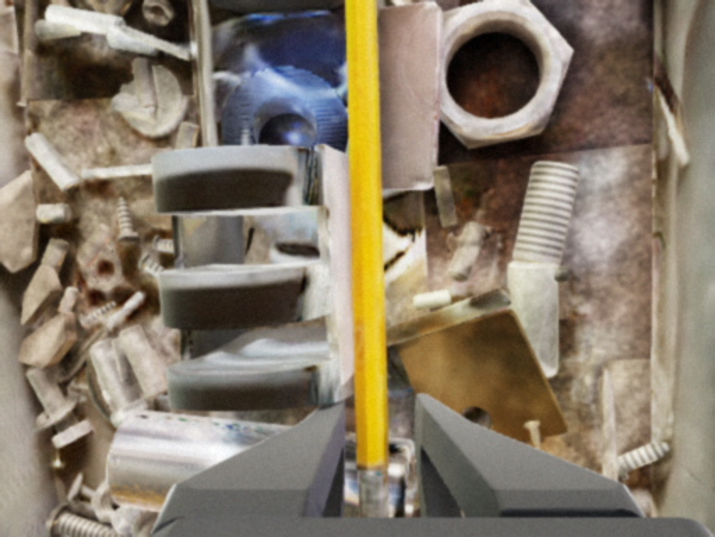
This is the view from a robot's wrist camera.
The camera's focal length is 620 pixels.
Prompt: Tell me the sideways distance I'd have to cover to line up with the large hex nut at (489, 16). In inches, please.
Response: 1 inch right

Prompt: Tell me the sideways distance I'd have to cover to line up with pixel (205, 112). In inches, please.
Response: 2 inches left

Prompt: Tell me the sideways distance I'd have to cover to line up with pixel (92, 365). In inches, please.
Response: 4 inches left

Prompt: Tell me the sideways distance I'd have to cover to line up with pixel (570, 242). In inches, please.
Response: 2 inches right

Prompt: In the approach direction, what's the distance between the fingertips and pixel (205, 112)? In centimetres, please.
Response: 5 centimetres

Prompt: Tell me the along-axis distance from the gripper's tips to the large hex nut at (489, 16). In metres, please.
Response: 0.04 metres

